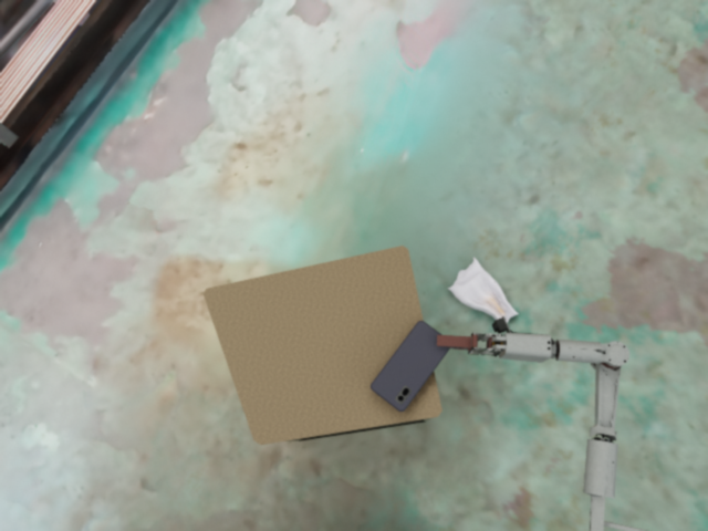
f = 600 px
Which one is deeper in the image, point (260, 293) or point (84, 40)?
point (84, 40)
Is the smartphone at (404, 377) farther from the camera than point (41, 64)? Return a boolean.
false
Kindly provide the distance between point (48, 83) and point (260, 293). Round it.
113 cm
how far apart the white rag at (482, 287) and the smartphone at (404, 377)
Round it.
66 cm
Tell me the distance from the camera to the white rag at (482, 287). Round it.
171 cm
